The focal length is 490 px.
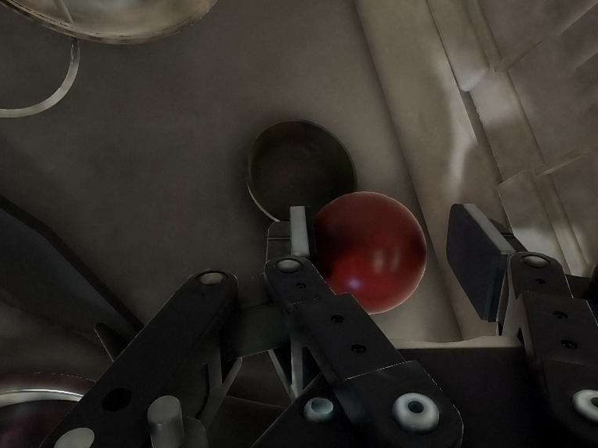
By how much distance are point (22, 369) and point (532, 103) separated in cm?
17.0

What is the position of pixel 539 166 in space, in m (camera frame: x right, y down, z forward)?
(0.073, -0.017, 0.150)

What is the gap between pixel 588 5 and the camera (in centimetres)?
13.4

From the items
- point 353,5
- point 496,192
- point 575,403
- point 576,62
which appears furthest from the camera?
point 353,5

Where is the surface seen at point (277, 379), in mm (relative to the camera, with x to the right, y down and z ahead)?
(-7, 50, 159)

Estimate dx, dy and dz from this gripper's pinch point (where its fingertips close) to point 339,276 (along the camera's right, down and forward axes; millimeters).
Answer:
(-15, 13, -24)

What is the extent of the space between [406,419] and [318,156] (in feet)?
0.435

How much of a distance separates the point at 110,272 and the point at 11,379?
1.76 inches

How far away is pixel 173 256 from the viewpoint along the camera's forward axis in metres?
0.161

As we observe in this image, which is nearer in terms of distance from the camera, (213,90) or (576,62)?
(576,62)

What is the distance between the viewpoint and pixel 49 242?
0.381 feet

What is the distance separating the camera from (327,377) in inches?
3.27

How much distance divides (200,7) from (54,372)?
10.8 cm

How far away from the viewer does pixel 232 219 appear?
171mm

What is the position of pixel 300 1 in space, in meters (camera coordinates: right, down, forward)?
(0.001, -0.097, 0.214)

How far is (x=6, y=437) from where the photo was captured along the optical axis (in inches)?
4.99

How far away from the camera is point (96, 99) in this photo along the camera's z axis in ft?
0.556

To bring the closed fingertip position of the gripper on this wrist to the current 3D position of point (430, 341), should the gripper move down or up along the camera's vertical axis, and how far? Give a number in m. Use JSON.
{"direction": "down", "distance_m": 0.040}

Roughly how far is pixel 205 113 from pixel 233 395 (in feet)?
0.324

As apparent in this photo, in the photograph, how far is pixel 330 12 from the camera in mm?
218

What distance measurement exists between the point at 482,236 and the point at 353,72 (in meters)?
0.104

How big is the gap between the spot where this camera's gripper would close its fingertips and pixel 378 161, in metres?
0.043

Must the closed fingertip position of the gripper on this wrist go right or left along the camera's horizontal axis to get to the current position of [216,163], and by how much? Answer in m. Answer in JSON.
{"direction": "left", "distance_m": 0.056}

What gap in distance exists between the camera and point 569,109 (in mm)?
143

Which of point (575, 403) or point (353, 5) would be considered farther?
point (353, 5)

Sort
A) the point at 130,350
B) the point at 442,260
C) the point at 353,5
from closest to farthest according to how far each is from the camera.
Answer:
the point at 130,350 → the point at 442,260 → the point at 353,5

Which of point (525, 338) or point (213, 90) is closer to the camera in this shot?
point (525, 338)
